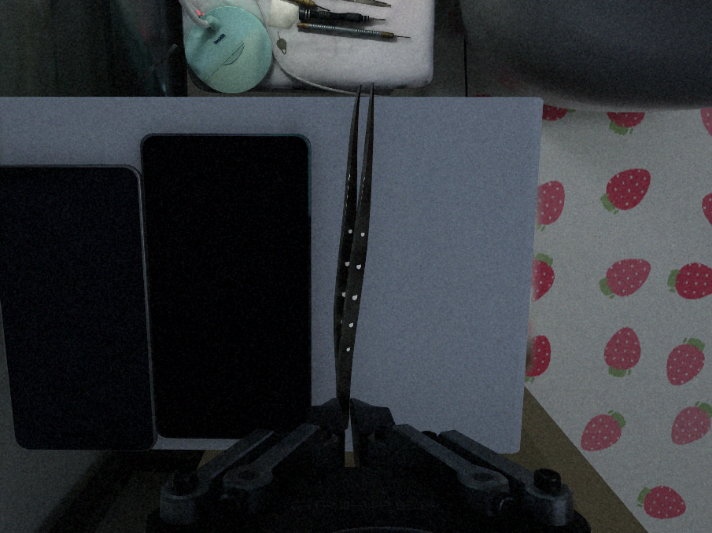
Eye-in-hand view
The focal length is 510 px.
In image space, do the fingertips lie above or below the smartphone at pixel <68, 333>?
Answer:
Below.
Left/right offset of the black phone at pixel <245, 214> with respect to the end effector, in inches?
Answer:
Left: 1.8 inches.
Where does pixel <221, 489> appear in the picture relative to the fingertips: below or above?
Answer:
Below.
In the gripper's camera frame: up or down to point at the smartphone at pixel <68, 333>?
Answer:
Up.
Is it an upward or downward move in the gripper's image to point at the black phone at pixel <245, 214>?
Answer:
Up.
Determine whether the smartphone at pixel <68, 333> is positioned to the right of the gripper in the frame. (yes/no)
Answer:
No.
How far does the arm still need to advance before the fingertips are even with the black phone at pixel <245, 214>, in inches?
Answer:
1.1 inches.
